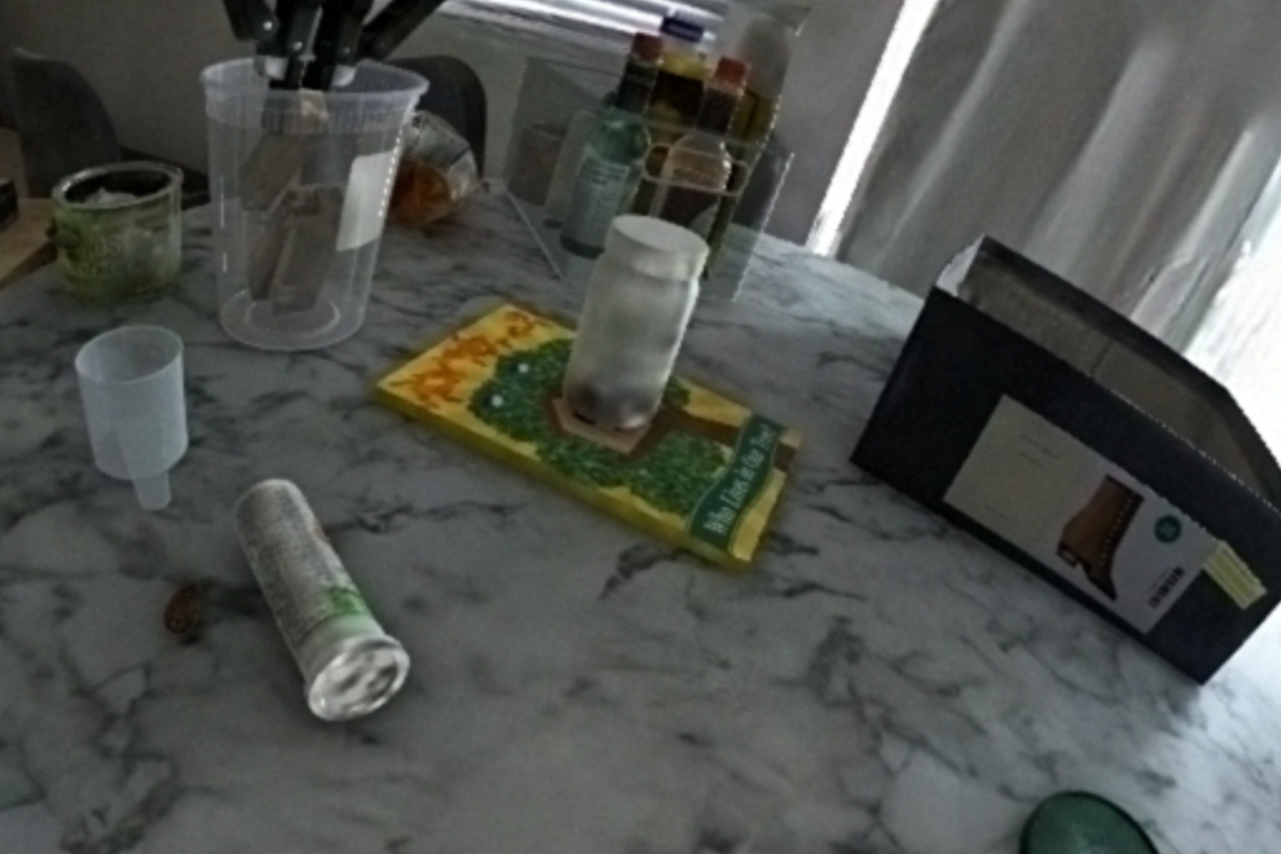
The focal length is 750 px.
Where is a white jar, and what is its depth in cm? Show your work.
Location: (604, 355)
Opposite edges: (577, 330), (672, 359)
Size in the image = √((672 - 577)² + (359 - 330)²) = 99 px
True size ≈ 4.7 cm
Distance = focal length · true size / size in the image = 750 · 4.7 / 99 = 35.6 cm
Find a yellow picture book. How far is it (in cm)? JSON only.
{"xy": [671, 460], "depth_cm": 36.0}
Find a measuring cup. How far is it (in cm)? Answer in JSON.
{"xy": [114, 388], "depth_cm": 22.4}
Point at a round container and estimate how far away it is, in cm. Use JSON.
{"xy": [151, 262], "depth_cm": 34.7}
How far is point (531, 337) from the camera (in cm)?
41.2
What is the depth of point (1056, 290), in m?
0.582
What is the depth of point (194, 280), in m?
0.379
